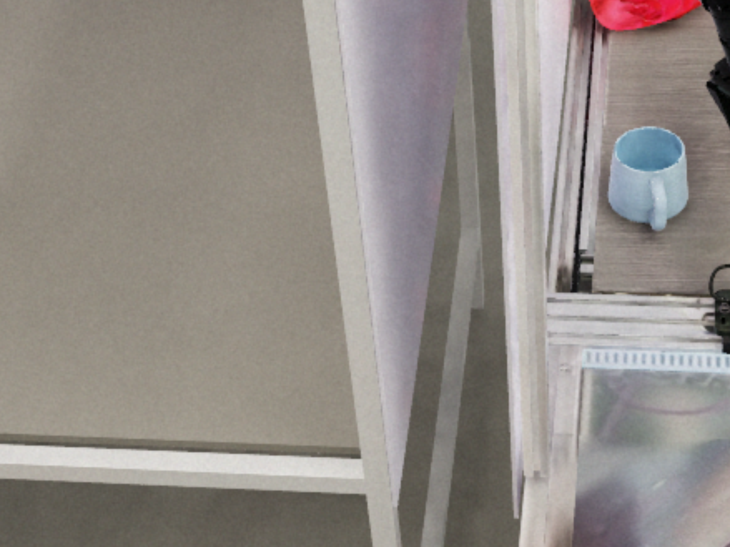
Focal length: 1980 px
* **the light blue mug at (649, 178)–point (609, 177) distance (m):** 0.13
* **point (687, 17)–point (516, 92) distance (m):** 1.06
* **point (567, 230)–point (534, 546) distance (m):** 0.56
